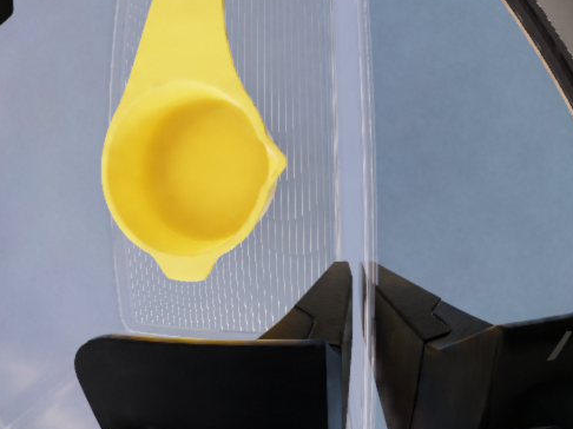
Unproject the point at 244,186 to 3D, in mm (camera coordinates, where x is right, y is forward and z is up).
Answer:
(-19, 183, 12)

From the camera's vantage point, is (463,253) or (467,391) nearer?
(467,391)

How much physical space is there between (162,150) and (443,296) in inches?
6.92

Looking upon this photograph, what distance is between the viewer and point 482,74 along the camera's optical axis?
206 millimetres

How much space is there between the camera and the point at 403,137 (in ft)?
0.715

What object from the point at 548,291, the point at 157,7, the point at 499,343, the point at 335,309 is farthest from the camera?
the point at 548,291

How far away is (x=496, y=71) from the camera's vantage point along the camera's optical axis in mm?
204

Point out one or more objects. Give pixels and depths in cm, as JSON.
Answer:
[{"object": "yellow measuring cup", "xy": [164, 147], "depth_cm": 18.6}]

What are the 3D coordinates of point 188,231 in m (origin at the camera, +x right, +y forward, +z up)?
(-0.046, 0.183, -0.008)

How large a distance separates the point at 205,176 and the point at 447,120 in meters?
0.137

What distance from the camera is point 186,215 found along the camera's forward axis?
188 mm

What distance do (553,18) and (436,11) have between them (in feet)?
3.578

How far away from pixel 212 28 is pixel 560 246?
22.7cm

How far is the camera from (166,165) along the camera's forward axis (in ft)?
0.617

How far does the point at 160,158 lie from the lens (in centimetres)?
18.7

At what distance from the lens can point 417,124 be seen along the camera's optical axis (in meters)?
0.216

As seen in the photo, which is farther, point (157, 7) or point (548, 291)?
point (548, 291)

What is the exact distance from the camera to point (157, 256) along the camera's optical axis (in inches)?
6.01
